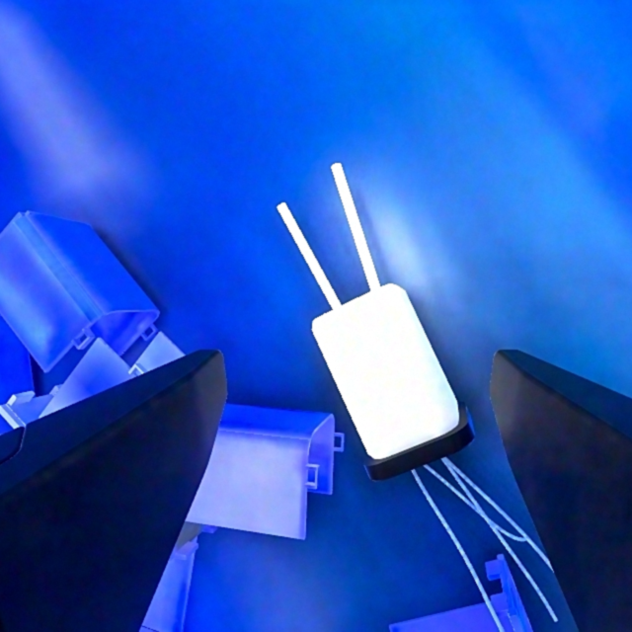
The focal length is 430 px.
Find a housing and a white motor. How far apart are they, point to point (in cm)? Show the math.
Housing: at (56, 259), depth ≈ 11.9 cm
White motor: at (384, 333), depth ≈ 10.1 cm
Difference across the image ≈ 9.2 cm
Depth difference = 11.9 - 10.1 = 1.8 cm
Distance = √(difference across the image² + depth difference²) = √(9.2² + 1.8²) = 9.4 cm
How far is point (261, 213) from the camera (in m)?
0.13
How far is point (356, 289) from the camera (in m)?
0.13
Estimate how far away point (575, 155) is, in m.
0.12
